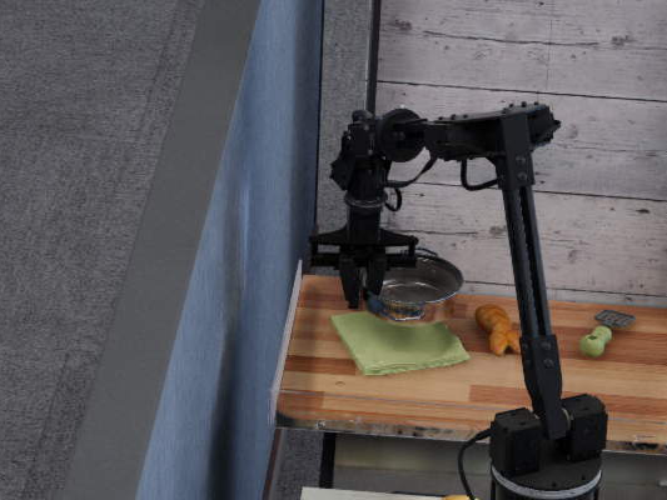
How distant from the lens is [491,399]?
2.867m

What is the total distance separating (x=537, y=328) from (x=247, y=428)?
0.802 meters

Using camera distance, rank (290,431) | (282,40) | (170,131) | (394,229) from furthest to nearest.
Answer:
1. (290,431)
2. (282,40)
3. (394,229)
4. (170,131)

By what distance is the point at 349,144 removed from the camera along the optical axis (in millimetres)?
2834

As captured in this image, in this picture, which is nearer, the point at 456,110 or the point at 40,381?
the point at 456,110

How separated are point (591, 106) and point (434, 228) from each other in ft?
0.666

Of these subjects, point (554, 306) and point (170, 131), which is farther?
point (554, 306)

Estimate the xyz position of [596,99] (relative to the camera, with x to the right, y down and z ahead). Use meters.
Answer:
(0.251, -0.144, 2.923)

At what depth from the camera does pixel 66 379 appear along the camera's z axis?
3.939 m

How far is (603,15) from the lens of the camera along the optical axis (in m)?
2.880

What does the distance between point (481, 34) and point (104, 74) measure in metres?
1.891

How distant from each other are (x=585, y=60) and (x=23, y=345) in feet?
4.315

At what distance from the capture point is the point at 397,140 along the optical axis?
107.99 inches

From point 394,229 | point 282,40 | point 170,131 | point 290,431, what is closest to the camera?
point 170,131

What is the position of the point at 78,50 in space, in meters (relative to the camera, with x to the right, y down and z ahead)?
(-0.401, -0.313, 4.795)

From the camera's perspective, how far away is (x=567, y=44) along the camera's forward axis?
2898 mm

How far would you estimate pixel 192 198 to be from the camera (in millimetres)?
2689

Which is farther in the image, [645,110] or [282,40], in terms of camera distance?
[282,40]

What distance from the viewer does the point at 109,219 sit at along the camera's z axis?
431.8 cm

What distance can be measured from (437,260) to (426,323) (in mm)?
86

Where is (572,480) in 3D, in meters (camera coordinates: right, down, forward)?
(0.202, 0.195, 2.579)

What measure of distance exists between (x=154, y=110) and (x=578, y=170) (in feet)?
5.714

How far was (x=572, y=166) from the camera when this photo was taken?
2.960 m
